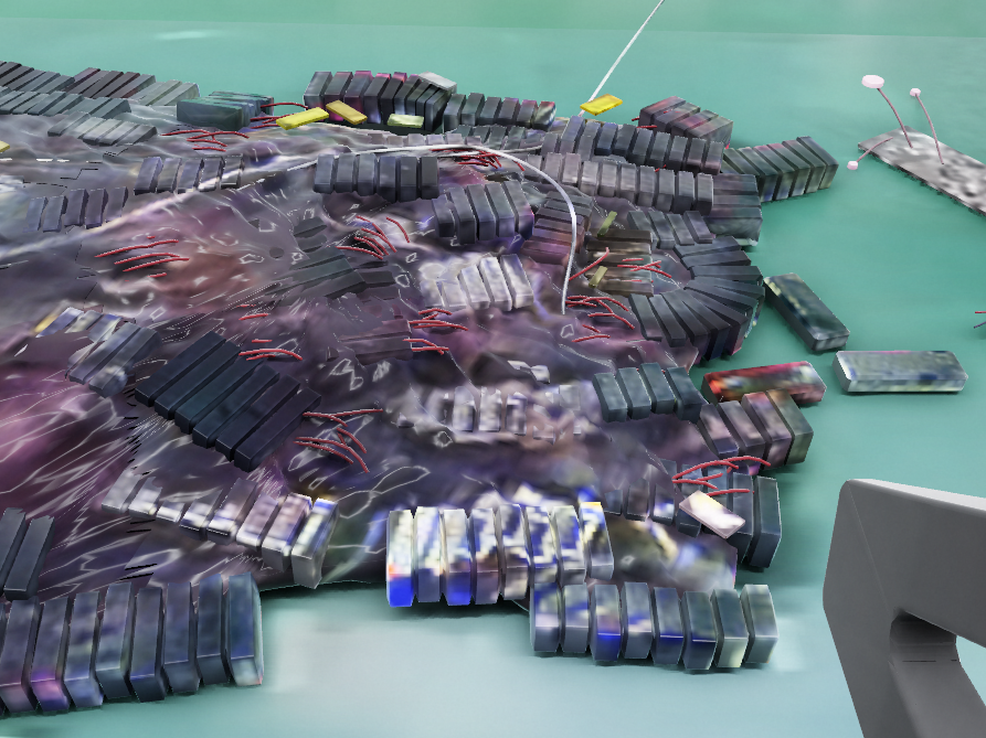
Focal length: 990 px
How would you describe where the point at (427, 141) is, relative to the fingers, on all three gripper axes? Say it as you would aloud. One centimetre right, one centimetre up, nineteen centimetres forward
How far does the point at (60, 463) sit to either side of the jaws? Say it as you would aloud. Six centimetres left
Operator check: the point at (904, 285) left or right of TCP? Right
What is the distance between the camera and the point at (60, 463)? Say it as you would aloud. Nineteen centimetres
